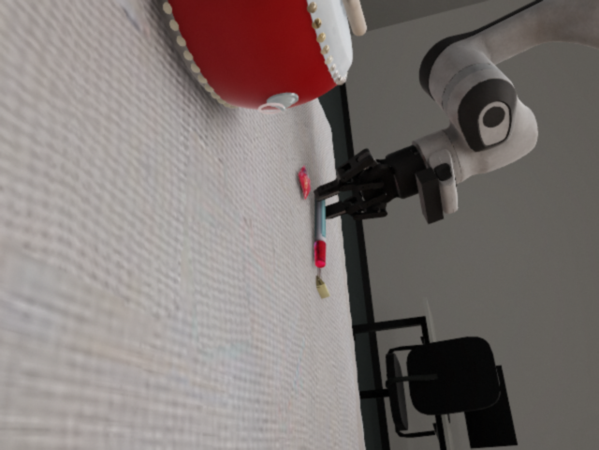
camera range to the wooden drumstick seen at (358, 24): 57cm.
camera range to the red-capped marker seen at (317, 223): 85cm.
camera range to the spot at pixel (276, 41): 42cm.
